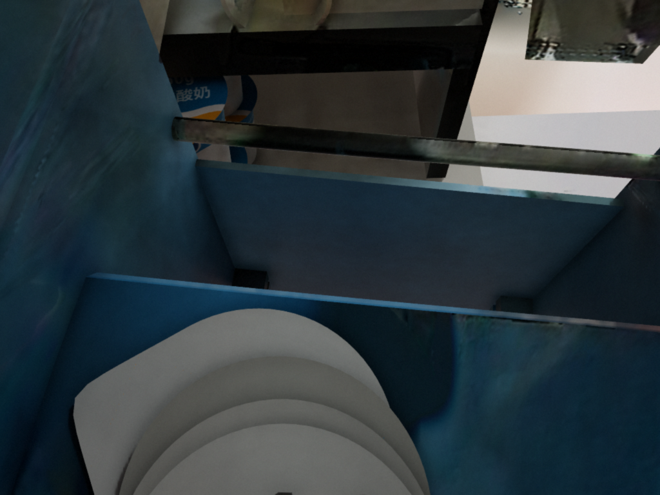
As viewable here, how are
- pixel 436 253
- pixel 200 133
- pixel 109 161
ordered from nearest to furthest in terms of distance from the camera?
pixel 109 161 → pixel 200 133 → pixel 436 253

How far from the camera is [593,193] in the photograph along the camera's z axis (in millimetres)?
1463

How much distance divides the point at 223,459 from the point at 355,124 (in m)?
0.520

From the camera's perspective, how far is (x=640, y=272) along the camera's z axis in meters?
0.237

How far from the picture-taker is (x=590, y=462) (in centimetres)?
14.3

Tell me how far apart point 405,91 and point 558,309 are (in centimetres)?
38.1

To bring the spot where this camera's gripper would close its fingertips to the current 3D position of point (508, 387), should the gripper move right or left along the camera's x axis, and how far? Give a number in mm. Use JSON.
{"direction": "right", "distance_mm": 50}

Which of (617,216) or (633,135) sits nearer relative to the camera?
(617,216)

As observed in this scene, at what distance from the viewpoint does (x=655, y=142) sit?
152.9cm

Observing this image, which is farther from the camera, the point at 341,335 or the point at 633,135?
the point at 633,135

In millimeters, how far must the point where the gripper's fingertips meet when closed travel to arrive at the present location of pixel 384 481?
34

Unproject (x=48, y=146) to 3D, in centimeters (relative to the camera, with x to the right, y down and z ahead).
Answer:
(-7.0, -2.5, 13.9)

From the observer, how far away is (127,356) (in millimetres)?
155

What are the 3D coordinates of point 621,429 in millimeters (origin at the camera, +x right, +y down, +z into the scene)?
(77, 48, 147)

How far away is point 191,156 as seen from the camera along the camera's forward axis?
25.7 cm

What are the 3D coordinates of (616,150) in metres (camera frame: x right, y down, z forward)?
(0.782, -0.265, 1.520)

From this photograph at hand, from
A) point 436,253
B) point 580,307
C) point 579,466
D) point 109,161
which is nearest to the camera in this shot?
point 579,466

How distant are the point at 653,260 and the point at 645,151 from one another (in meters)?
1.504

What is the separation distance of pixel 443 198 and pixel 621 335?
0.399 ft

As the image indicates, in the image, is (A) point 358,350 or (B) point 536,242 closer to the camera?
(A) point 358,350

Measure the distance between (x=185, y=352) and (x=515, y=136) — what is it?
1539 millimetres

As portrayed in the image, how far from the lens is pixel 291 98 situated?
24.99 inches

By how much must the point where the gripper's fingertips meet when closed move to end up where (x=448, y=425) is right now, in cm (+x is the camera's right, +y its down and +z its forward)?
(3.3, -0.3, 4.5)

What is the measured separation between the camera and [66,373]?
0.499ft

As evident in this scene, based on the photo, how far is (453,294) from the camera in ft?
1.244

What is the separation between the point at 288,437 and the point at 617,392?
90 mm
